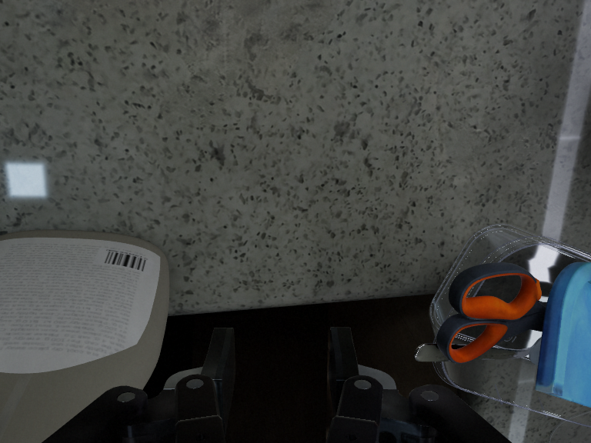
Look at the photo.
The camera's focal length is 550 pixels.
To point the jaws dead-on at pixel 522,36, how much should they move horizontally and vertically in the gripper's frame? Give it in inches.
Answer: Right 6 in and up 5 in
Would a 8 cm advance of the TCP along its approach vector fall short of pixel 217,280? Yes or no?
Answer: Yes
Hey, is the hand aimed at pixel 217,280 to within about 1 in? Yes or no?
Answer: No
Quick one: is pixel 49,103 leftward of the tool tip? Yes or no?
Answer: Yes
